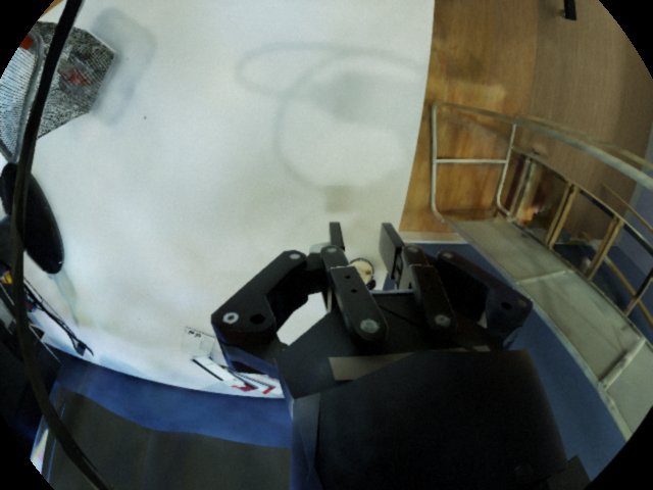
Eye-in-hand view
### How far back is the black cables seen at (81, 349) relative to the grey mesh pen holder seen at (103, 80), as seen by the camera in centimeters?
It's 24.9 cm farther away.

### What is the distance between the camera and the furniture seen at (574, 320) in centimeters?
About 43.2 cm from the camera.

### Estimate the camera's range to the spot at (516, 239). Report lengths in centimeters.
About 84.4 cm.

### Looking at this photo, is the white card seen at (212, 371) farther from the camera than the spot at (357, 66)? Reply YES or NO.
YES

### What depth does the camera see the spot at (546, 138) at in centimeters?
Depth: 86.6 cm.

